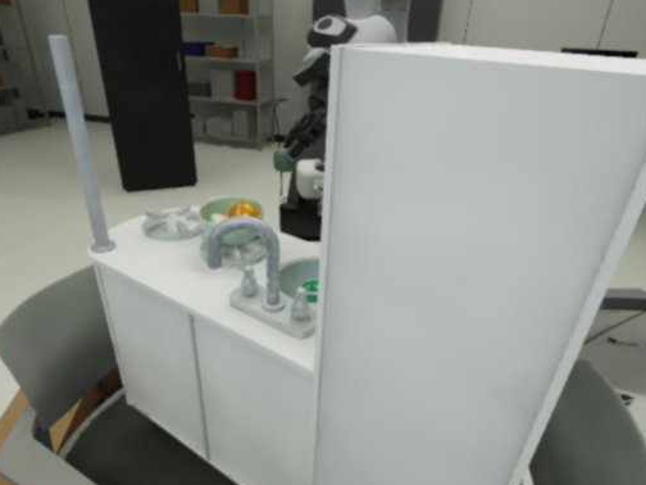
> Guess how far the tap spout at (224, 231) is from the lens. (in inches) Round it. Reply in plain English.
22in.
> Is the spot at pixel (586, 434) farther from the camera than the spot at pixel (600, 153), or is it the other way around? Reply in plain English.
That's the spot at pixel (586, 434).
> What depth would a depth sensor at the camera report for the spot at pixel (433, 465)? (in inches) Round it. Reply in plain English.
19in from the camera.
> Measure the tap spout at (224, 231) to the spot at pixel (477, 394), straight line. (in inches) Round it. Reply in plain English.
It comes to 14in.
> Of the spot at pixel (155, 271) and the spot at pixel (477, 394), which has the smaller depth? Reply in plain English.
I'd say the spot at pixel (477, 394).
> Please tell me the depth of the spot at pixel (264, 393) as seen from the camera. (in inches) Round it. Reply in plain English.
I'd estimate 25in.
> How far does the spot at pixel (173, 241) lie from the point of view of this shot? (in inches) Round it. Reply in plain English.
Its depth is about 33in.
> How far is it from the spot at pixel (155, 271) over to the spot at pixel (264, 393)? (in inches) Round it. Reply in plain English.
That's roughly 12in.
